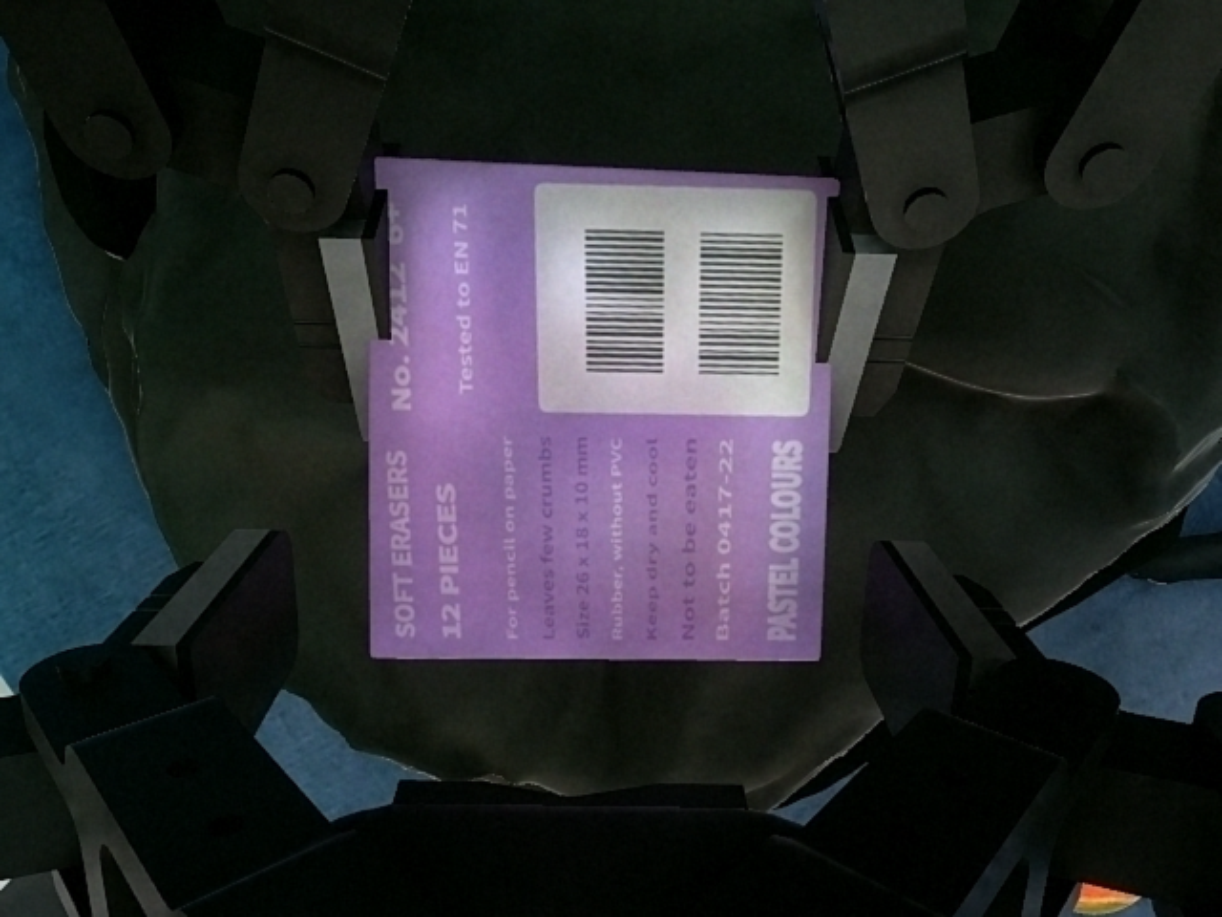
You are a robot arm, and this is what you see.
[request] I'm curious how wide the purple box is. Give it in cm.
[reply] 6.1
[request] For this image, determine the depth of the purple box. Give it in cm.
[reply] 13.2
